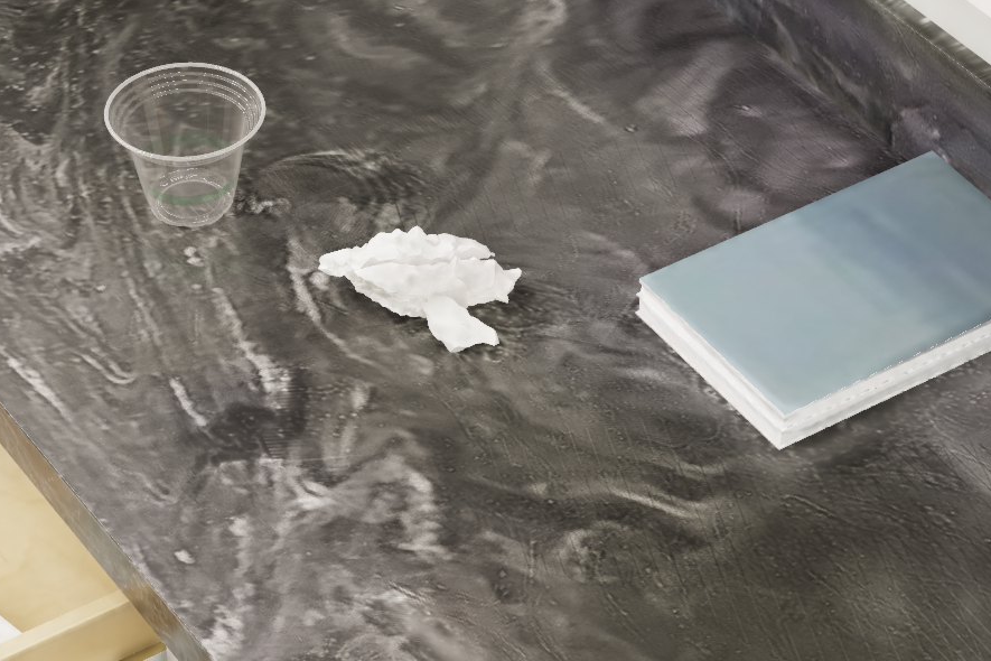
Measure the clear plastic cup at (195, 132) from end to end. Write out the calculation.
Physical size ≈ 9.8 cm
Opposite edges: (160, 66), (232, 200)
Apparent size = √((232 − 160)² + (200 − 66)²) = 152 px
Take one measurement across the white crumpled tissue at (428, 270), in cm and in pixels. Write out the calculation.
Physical size ≈ 6.1 cm
Opposite edges: (400, 315), (450, 235)
Apparent size = √((450 − 400)² + (315 − 235)²) = 94 px
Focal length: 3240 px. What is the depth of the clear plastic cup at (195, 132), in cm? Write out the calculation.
Distance from the camera = focal length × physical size ÷ apparent size = 3240 × 9.8 ÷ 152 = 208.9 cm
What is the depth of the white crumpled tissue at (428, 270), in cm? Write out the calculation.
Distance from the camera = focal length × physical size ÷ apparent size = 3240 × 6.1 ÷ 94 = 210.3 cm
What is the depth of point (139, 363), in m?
1.949
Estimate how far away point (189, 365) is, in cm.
194.7
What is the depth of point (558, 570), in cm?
181.5
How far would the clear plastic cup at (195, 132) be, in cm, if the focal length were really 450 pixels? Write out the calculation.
Distance from the camera = focal length × physical size ÷ apparent size = 450 × 9.8 ÷ 152 = 29.0 cm
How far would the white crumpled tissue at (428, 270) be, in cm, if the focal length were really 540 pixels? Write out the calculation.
Distance from the camera = focal length × physical size ÷ apparent size = 540 × 6.1 ÷ 94 = 35.0 cm
